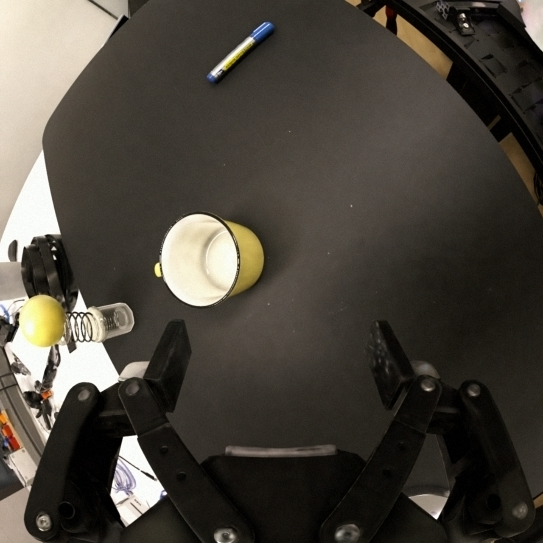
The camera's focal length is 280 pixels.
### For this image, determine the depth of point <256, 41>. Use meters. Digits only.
0.30

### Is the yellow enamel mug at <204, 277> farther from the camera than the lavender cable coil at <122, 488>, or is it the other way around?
lavender cable coil

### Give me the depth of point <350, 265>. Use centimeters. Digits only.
30

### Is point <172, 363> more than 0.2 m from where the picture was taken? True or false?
False.

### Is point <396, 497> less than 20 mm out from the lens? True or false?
False.

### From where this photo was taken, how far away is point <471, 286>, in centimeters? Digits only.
26

